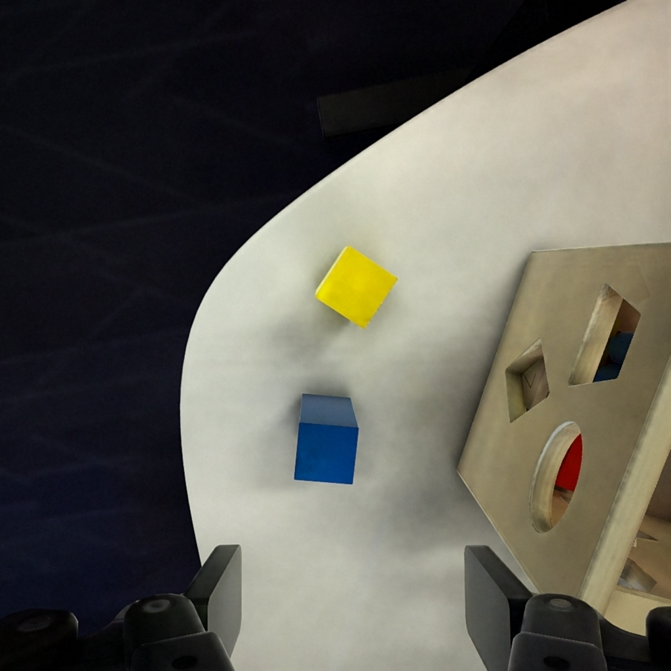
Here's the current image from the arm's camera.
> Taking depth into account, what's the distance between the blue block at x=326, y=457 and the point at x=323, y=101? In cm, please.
82.6 centimetres
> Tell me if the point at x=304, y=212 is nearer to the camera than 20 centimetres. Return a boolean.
false
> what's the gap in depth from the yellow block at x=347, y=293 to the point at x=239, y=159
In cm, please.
77.0 centimetres
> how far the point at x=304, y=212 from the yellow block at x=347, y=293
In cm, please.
7.8 centimetres
